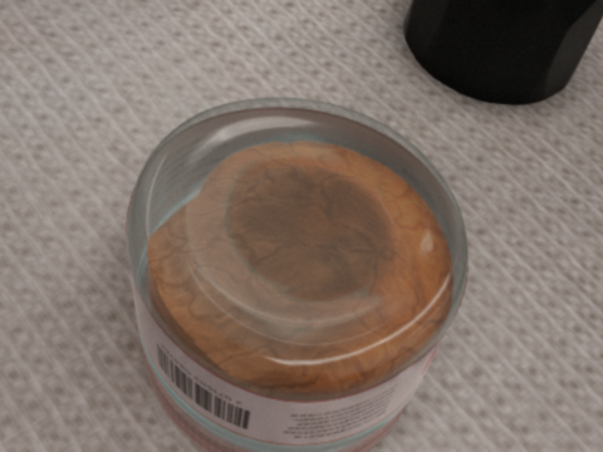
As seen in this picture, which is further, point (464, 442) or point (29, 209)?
point (29, 209)

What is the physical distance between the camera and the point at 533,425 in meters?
0.248

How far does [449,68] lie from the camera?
1.044ft

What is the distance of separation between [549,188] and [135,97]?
155mm

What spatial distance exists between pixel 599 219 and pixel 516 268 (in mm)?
42

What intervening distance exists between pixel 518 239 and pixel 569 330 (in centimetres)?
3.7

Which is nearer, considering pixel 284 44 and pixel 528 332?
pixel 528 332

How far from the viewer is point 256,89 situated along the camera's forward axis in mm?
311

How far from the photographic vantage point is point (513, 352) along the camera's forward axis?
261 mm

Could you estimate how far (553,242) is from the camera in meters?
0.288

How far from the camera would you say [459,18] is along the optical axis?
30.2cm

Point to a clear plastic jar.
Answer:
[333, 313]

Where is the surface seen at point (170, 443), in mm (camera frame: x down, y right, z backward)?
(61, -37, -232)

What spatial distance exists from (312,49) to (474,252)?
4.19 inches

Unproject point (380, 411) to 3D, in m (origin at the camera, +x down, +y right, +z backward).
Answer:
(0.046, 0.019, -0.204)

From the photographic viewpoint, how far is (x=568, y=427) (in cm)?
24.9

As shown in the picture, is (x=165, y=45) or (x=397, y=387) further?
(x=165, y=45)

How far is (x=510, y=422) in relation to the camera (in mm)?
248
